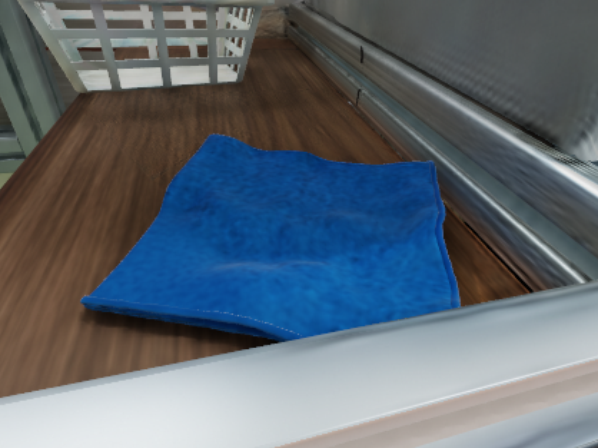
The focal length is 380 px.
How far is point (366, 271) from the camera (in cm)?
11.5
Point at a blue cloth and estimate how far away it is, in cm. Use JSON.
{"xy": [283, 208], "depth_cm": 13.9}
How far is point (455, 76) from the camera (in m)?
0.16
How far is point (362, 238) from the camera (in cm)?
12.5
